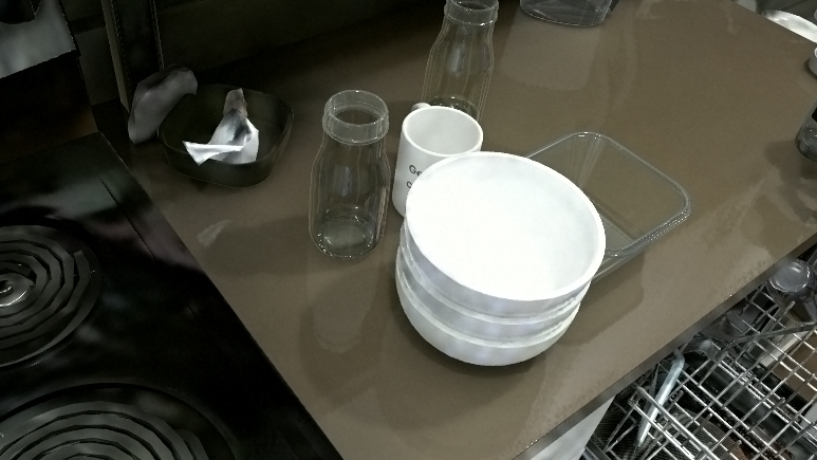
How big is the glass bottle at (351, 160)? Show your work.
True size ≈ 16.7 cm
Endpoints: (345, 260), (356, 90)
Size in pixels = sqrt((356 - 345)^2 + (260 - 90)^2) = 170 px
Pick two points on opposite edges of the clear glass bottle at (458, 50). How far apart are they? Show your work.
True size ≈ 6.9 cm
Endpoints: (433, 44), (493, 59)
Size in pixels = sqrt((493 - 433)^2 + (59 - 44)^2) = 62 px
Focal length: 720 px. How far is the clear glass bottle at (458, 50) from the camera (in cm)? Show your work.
Distance = focal length * true size / size in pixels = 720 * 6.9 / 62 = 80.1 cm
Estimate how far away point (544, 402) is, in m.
0.618
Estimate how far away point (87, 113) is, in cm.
80.6
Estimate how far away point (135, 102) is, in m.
0.799
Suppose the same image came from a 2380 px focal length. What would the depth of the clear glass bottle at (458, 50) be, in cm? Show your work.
Distance = focal length * true size / size in pixels = 2380 * 6.9 / 62 = 264.9 cm
